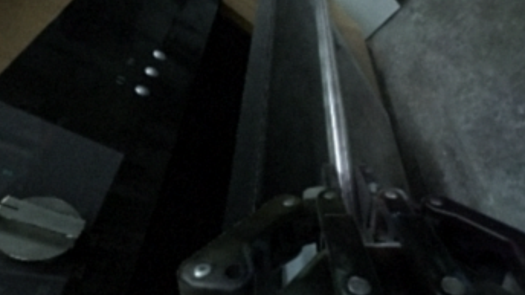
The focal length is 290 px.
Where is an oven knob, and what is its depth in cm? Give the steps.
Location: (16, 234)
Endpoints: (37, 264), (39, 197)
Apparent size = √((39 − 37)² + (264 − 197)²) = 67 px
Physical size ≈ 3.9 cm
Depth = focal length × physical size / apparent size = 290 × 3.9 / 67 = 16.9 cm
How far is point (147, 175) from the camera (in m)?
0.238
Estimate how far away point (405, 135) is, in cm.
86.6
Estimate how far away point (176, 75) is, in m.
0.311
